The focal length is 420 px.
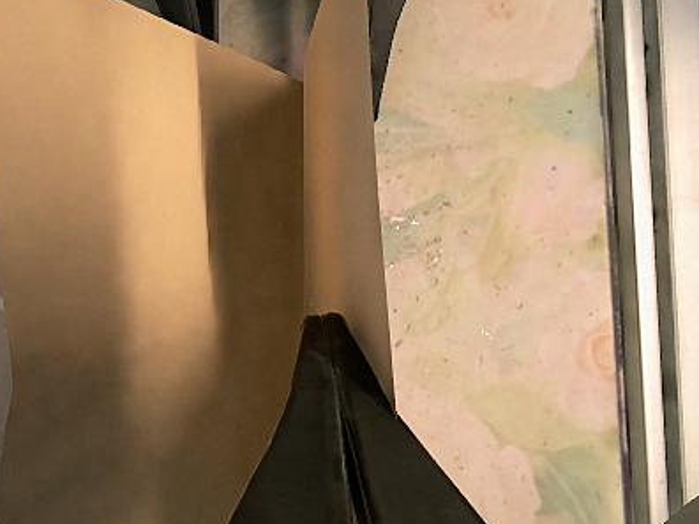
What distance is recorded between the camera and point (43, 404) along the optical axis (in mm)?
88

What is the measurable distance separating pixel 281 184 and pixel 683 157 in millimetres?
208

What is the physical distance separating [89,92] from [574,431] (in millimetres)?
264

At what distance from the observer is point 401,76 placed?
8.11 inches

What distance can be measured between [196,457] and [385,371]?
9.2 centimetres

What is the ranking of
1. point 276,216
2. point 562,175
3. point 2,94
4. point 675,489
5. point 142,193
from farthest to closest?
point 675,489
point 562,175
point 276,216
point 142,193
point 2,94

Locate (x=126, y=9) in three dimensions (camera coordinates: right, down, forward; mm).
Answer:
(-63, -70, 99)

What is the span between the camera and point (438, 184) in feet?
0.712

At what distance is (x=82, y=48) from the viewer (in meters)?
0.090

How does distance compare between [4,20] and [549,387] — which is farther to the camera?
[549,387]

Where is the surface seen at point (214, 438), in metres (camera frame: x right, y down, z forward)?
(-0.047, 0.056, 0.142)

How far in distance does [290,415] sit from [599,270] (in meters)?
0.214

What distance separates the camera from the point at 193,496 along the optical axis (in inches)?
5.39

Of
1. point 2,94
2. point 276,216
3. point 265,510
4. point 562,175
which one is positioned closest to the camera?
point 265,510

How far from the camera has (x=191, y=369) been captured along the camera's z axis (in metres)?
0.127

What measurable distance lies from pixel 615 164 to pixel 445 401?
16.0 centimetres

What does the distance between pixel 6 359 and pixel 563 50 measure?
31.9 cm

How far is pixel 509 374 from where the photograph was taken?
23.7 cm

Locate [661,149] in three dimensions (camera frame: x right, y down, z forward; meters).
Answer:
(0.157, -0.063, 0.241)

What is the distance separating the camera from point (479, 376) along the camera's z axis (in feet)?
0.769

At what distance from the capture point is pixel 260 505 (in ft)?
0.180

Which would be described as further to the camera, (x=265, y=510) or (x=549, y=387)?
(x=549, y=387)

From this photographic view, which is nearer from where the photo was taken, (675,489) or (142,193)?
(142,193)
